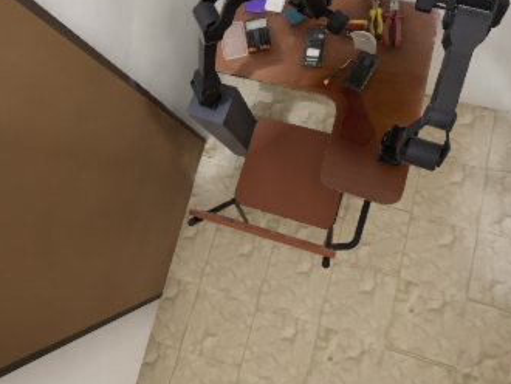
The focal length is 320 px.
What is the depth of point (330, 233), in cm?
111.8
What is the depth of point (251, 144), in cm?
131.7
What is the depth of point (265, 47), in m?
1.10
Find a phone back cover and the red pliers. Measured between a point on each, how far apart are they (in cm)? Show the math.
Phone back cover: at (356, 76), depth ≈ 105.9 cm
Red pliers: at (398, 30), depth ≈ 105.9 cm
Gap across the image ≈ 20.7 cm
Depth gap = 105.9 − 105.9 = 0.0 cm
Straight-line distance = √(gap across the image² + depth gap²) = √(20.7² + 0.0²) = 20.7 cm
